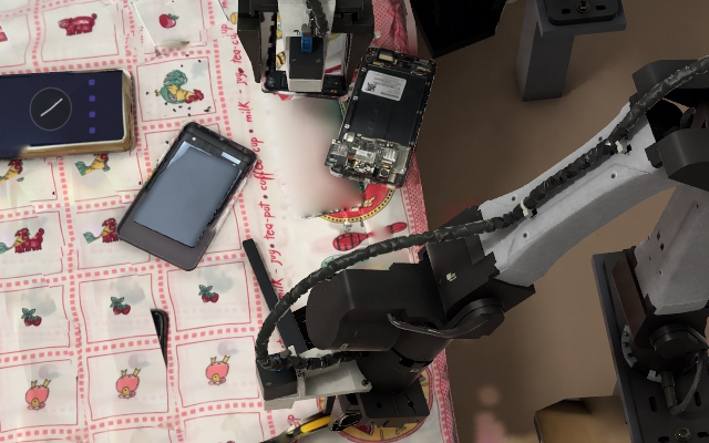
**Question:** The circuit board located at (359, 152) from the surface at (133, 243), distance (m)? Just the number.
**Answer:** 0.23

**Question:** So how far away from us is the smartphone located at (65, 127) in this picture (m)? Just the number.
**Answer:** 2.07

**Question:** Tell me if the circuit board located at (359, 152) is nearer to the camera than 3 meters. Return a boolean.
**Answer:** True

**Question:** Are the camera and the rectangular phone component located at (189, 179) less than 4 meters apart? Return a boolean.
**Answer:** True

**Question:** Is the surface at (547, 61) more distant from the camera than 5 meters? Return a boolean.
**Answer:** False

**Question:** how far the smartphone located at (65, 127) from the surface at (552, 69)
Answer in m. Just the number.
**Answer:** 0.57

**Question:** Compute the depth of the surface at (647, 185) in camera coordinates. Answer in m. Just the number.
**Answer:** 1.61

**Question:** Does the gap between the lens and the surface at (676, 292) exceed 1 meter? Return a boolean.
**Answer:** True

